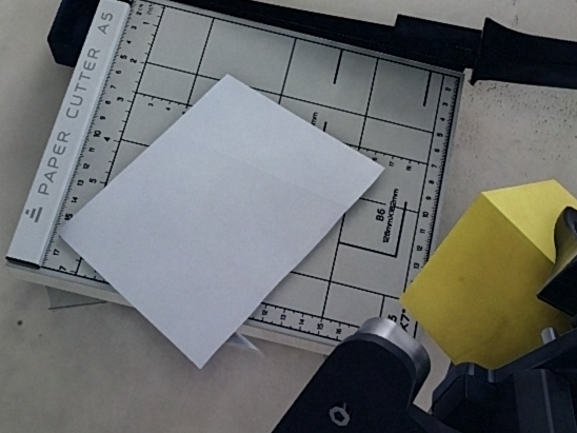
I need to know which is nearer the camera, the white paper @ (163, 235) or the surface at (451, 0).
the white paper @ (163, 235)
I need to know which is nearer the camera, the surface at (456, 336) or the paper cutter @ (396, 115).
the surface at (456, 336)
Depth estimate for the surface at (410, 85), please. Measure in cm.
approximately 46.8 centimeters
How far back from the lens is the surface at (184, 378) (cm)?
approximately 44.1 centimeters
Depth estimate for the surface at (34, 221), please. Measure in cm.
approximately 41.4 centimeters
